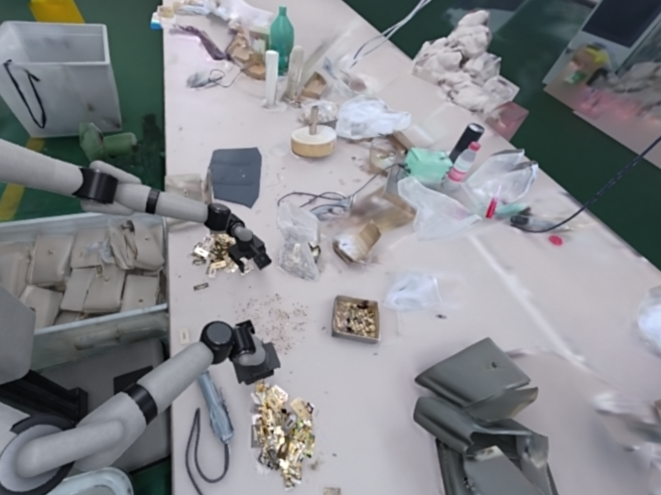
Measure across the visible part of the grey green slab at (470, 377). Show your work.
Actual size ≈ 14.5 cm
Opposite edges: (457, 352), (482, 401)
Size in pixels = sqrt((482 - 457)^2 + (401 - 352)^2) = 55 px
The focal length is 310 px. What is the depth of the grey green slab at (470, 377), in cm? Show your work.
Distance = focal length * actual size / size in pixels = 310 * 14.5 / 55 = 81.7 cm
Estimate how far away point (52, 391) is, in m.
0.990
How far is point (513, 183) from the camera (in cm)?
128.7
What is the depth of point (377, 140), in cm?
159.3
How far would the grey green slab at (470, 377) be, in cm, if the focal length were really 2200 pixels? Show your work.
Distance = focal length * actual size / size in pixels = 2200 * 14.5 / 55 = 580.0 cm
